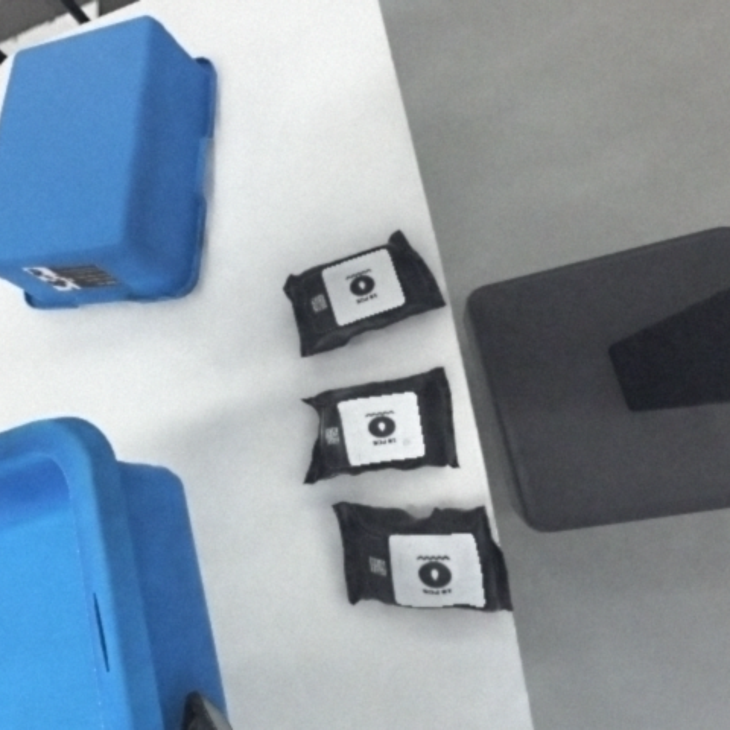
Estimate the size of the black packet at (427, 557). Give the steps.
Real span ≈ 12.4 cm
Edge pixels: (343, 555), (504, 559)
Span in the image = sqrt((504 - 343)^2 + (559 - 555)^2) = 161 px
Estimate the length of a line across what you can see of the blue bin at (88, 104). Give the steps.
Real span ≈ 30.2 cm
Edge pixels: (82, 304), (108, 24)
Span in the image = sqrt((108 - 82)^2 + (304 - 24)^2) = 281 px
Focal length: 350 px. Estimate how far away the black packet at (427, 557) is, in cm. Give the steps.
Distance from the camera = focal length * real span / span in the image = 350 * 12.4 / 161 = 27.0 cm
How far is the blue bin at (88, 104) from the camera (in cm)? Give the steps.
Distance from the camera = focal length * real span / span in the image = 350 * 30.2 / 281 = 37.6 cm
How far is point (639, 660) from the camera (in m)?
0.857
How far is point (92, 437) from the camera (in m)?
0.133
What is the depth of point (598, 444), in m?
0.729
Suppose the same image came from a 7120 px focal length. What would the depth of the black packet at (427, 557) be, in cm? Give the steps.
Distance from the camera = focal length * real span / span in the image = 7120 * 12.4 / 161 = 548.4 cm
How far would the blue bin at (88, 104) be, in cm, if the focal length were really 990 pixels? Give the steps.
Distance from the camera = focal length * real span / span in the image = 990 * 30.2 / 281 = 106.4 cm
